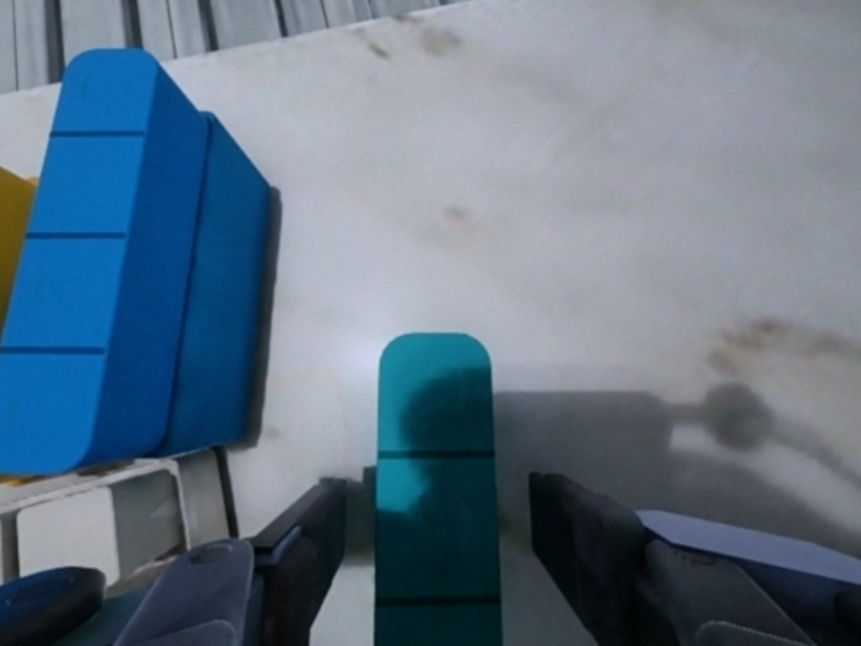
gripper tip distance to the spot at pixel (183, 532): 0.091 m.
